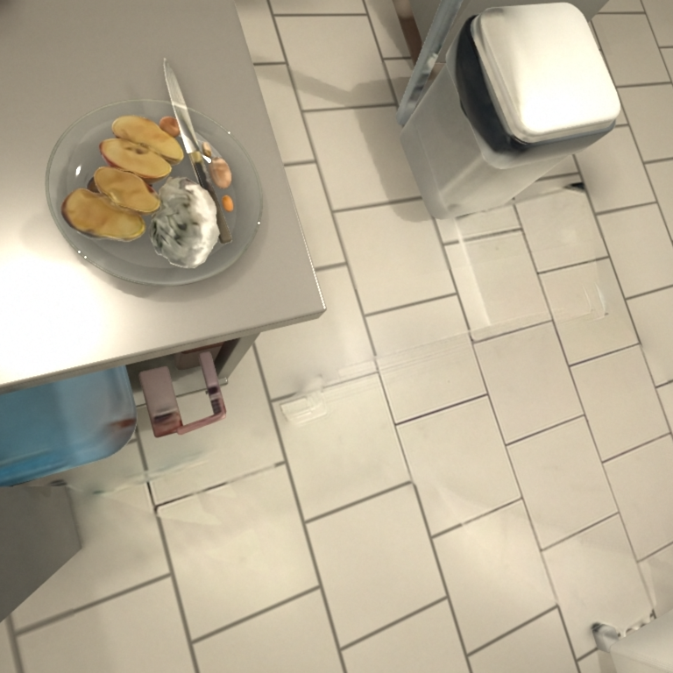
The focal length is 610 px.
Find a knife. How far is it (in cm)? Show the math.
Position in the image: (195, 159)
Edge pixels: (163, 63), (226, 243)
Span in pixels = sqrt((226 - 163)**2 + (243 - 63)**2) = 191 px
Real span ~ 21.2 cm
Distance = focal length * real span / span in pixels = 610 * 21.2 / 191 = 67.7 cm
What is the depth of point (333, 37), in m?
1.878
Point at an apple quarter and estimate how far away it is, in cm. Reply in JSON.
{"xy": [131, 128], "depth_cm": 64.1}
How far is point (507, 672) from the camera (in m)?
1.637
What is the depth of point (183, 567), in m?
1.396
